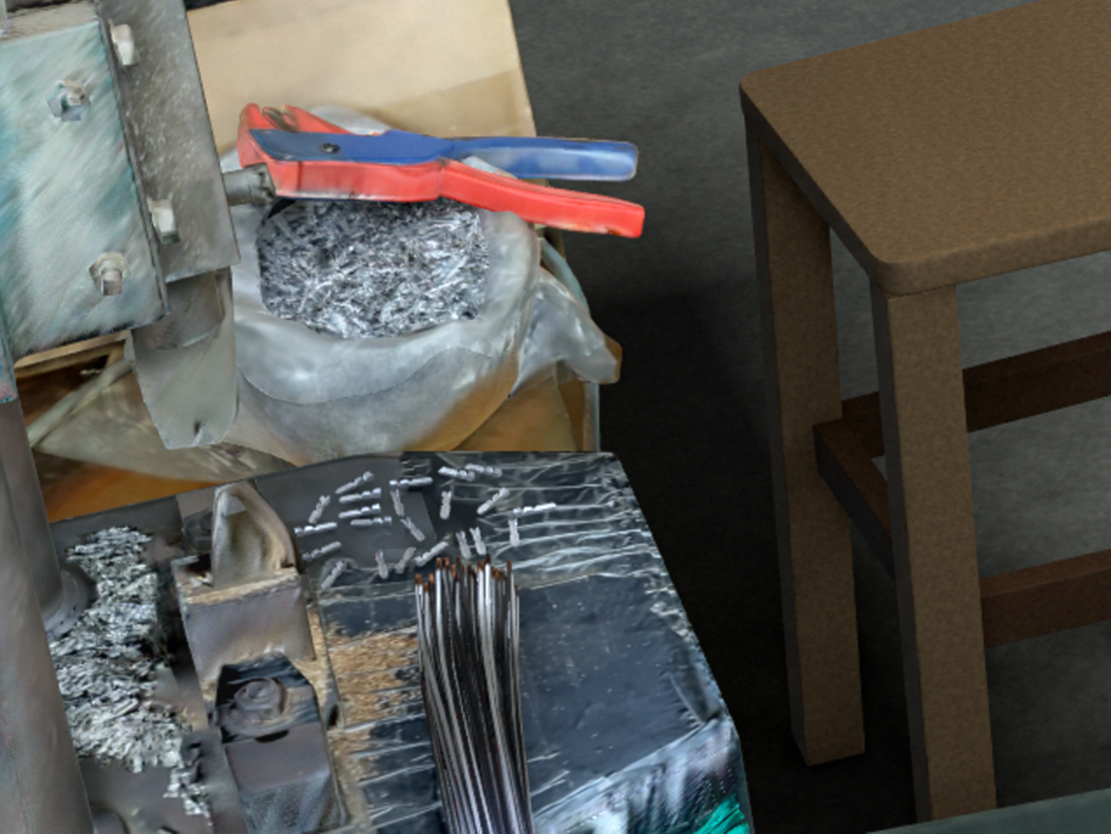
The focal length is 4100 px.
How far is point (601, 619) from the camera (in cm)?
153.3
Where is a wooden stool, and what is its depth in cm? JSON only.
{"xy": [945, 200], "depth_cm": 252.2}
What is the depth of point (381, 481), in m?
1.644
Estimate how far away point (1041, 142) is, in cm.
257.0
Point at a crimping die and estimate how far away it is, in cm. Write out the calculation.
Location: (266, 761)
Opposite edges: (197, 673), (326, 642)
Size in pixels = √((326 - 197)² + (673 - 642)²) = 133 px
Actual size ≈ 5.0 cm
Distance = focal length · actual size / size in pixels = 4100 · 5.0 / 133 = 154.1 cm
